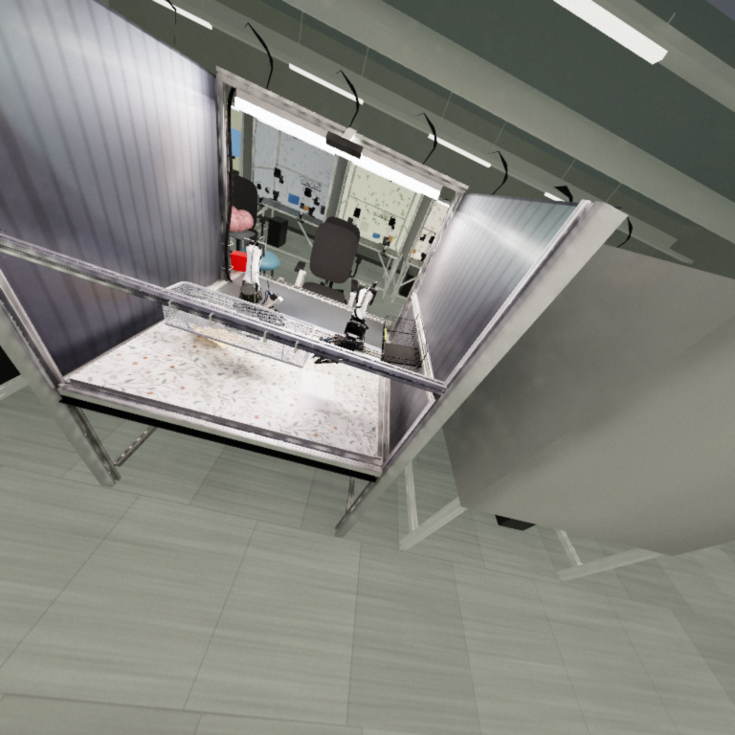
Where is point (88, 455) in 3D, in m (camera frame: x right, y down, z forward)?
(-1.190, 0.374, 1.020)

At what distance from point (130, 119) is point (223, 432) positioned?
1064 mm

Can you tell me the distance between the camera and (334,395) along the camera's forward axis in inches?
45.29

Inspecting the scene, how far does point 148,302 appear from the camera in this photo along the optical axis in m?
1.081

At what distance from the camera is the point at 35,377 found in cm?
74.2

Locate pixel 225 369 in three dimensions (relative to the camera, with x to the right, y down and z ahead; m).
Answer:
(-0.622, 0.010, 1.046)

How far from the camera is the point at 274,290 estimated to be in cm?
172.5

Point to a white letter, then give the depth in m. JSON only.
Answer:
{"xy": [323, 387], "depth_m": 1.166}

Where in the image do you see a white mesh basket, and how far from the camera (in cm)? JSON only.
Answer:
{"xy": [256, 351], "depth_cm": 68.3}

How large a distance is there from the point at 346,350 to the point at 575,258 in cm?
50.3

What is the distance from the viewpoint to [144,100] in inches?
31.11

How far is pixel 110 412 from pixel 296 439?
653 mm

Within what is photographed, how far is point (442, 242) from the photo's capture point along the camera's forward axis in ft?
4.277

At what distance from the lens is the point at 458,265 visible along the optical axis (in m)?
0.970

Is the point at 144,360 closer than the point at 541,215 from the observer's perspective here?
No

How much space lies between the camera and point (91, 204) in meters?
0.745

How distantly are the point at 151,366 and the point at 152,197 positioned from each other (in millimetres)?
655

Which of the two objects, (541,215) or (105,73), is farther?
(105,73)

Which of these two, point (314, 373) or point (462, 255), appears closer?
point (462, 255)
